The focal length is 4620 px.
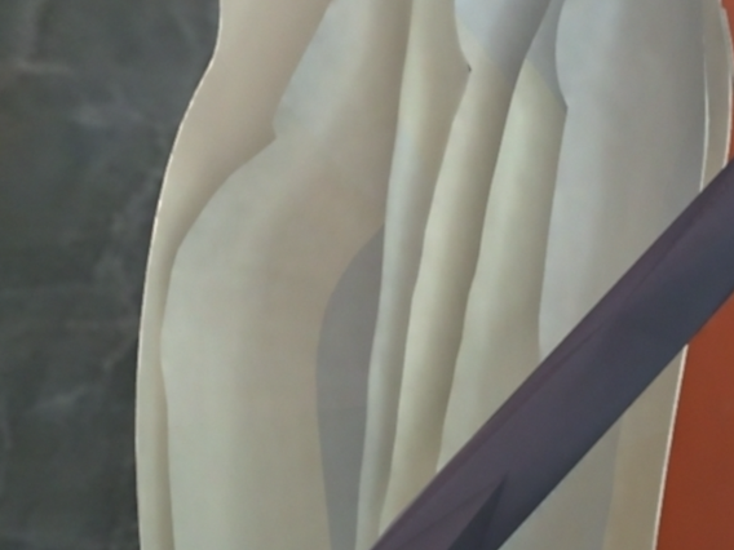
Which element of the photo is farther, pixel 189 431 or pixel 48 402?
pixel 48 402

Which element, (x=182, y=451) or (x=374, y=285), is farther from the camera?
(x=374, y=285)

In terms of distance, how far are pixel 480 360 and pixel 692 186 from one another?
55mm

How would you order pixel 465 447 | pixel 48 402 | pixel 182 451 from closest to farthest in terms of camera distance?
pixel 465 447 < pixel 182 451 < pixel 48 402

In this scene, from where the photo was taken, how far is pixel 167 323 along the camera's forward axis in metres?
0.518

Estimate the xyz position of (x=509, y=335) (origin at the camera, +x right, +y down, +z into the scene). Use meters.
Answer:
(0.016, 0.007, 0.529)

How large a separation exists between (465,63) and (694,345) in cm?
7.4

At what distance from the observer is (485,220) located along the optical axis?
20.26 inches

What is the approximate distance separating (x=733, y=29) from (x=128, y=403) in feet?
0.462

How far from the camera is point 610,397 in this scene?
313mm

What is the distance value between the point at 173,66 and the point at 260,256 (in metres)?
0.146

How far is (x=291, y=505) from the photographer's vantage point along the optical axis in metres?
0.546

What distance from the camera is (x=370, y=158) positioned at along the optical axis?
0.541 meters

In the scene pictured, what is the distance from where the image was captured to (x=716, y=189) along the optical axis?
312 millimetres

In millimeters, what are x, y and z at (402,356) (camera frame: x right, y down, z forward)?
(4, 9, 529)

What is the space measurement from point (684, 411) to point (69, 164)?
0.181m

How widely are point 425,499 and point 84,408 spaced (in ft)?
1.047

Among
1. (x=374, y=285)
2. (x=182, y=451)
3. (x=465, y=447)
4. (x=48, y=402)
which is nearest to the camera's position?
(x=465, y=447)

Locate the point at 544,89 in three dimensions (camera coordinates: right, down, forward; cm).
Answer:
(2.0, -2.1, 52.5)

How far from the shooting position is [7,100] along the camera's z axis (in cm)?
67.2

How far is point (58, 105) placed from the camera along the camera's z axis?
2.202 feet

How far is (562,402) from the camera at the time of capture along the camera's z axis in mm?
312
